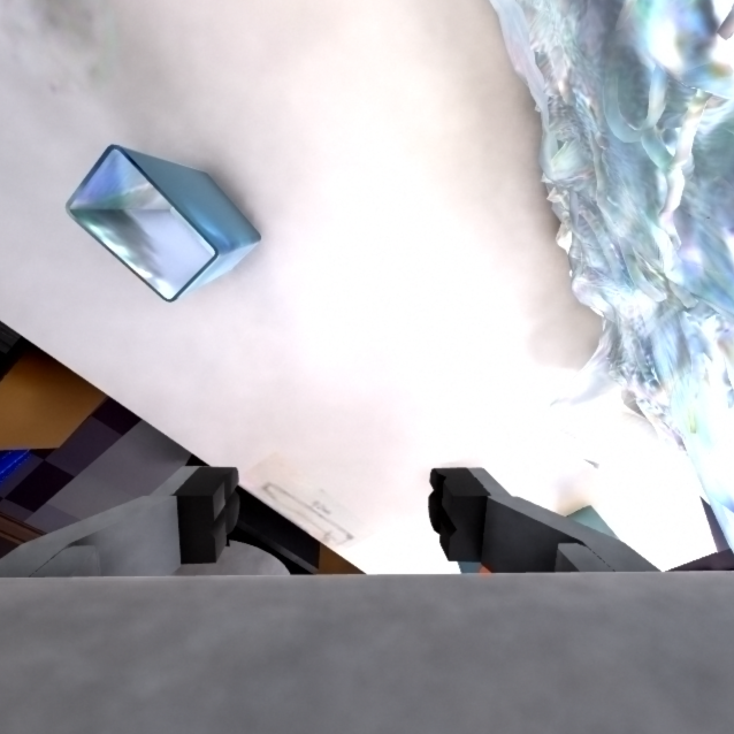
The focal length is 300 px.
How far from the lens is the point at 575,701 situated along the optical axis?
0.086 feet

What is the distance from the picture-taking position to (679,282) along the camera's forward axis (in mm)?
104

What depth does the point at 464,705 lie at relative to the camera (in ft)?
0.083

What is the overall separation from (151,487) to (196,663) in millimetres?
1443

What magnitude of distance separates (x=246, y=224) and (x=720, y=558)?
110.8cm

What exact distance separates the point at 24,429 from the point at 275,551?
0.621 m

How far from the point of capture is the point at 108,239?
9.8 centimetres

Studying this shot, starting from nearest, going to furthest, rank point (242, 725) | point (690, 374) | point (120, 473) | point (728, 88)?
point (242, 725)
point (728, 88)
point (690, 374)
point (120, 473)

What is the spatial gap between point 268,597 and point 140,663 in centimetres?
1.2

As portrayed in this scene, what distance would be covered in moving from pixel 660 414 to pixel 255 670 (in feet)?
0.581

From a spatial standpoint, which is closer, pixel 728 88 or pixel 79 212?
pixel 728 88

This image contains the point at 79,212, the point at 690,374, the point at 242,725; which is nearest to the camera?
the point at 242,725

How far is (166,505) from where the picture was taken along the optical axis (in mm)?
63

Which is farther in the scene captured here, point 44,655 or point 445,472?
point 445,472

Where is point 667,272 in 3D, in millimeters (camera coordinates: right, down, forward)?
(94, -30, 101)

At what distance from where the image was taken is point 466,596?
0.035m

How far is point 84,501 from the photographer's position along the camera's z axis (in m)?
1.106

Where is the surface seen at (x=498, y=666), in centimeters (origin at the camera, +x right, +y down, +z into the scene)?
(1.2, 2.8, 2.8)

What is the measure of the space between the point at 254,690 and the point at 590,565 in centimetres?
5.4

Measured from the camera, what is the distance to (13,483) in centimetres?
103.2

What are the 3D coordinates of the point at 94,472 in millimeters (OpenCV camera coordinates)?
(-1041, 397, 1044)

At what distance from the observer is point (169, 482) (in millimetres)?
70

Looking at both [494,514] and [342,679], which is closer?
[342,679]
